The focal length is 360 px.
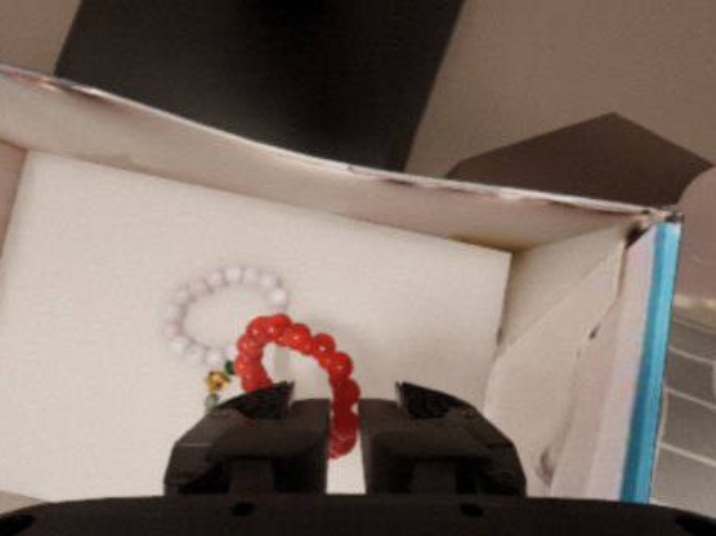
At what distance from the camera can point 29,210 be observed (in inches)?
9.25

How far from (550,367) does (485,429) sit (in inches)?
3.63

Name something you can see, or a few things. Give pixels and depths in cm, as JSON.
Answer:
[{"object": "pale bead bracelet", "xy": [267, 277], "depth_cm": 22.7}, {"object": "red bead bracelet", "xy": [285, 335], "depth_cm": 15.0}]

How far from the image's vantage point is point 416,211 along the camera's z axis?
19.0 cm

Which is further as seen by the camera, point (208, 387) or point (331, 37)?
point (331, 37)

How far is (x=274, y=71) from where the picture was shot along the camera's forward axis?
546 millimetres

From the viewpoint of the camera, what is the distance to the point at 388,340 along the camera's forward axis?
23.9 cm

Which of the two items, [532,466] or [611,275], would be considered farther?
[532,466]

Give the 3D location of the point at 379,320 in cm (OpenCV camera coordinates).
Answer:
(1.4, 3.5, 24.0)

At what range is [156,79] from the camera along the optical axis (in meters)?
0.534

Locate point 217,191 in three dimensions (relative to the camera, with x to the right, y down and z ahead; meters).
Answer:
(-0.098, -0.053, 0.244)

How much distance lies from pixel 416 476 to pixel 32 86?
0.190 meters

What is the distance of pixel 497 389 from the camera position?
22.5cm

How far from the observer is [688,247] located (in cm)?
61.5

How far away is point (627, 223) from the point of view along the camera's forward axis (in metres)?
0.149

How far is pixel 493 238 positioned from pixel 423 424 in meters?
0.143

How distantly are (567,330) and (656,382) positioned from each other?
1.80 inches

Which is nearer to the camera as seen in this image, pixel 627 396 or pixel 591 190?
pixel 627 396
